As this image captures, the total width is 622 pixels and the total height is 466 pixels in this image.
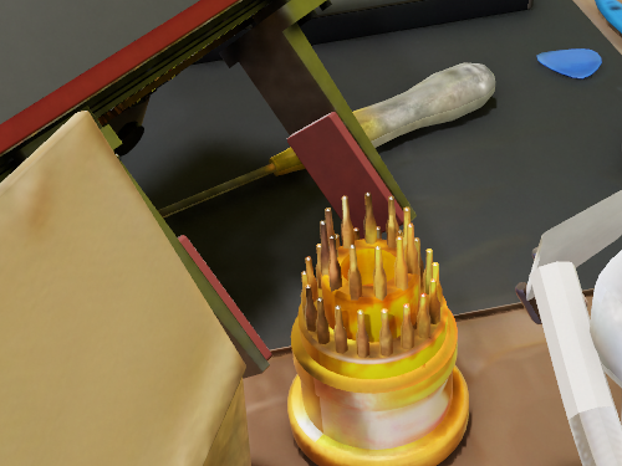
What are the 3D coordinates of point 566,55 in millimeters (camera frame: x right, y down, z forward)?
(120, -84, 505)

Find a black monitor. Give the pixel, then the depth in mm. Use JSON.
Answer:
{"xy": [376, 19], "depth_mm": 534}

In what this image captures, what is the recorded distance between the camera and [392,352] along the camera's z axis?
29.8 centimetres

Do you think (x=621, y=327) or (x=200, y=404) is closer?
(x=200, y=404)

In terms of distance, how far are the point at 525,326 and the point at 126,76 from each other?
0.165 metres

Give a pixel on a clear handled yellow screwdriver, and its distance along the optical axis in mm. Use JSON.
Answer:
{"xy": [429, 108], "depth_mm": 457}

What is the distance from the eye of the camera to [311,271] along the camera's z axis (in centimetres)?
31.2

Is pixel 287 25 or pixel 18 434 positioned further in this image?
pixel 287 25

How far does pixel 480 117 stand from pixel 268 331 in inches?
6.20

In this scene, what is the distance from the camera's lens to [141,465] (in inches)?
6.93

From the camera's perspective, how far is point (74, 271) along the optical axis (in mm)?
168

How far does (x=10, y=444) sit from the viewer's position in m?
0.150

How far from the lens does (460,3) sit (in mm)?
538

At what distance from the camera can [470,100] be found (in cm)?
46.2

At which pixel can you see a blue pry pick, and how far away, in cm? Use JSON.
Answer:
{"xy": [577, 61], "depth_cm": 50.0}

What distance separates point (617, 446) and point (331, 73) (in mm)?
317

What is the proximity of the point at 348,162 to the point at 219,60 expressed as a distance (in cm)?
21.2

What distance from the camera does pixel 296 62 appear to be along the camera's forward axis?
0.330m

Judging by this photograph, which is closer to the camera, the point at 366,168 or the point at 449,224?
the point at 366,168

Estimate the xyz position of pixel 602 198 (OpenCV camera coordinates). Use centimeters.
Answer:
(11.3, -1.4, 41.8)
